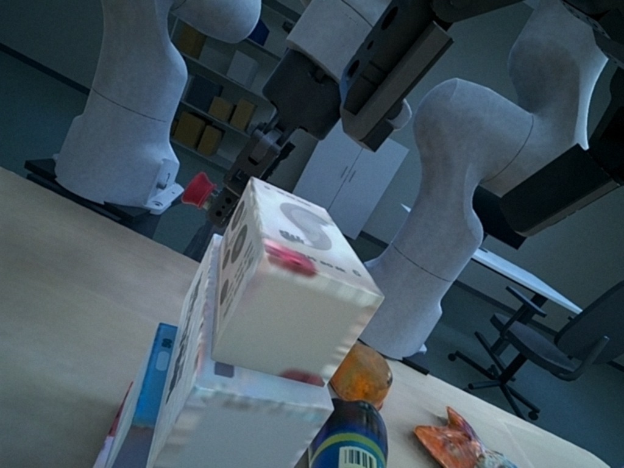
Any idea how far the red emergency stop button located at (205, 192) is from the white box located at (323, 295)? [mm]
248
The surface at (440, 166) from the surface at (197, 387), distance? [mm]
420
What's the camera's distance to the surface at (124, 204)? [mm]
507
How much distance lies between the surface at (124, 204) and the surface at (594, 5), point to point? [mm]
551
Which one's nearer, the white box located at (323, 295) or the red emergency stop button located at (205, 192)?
white box
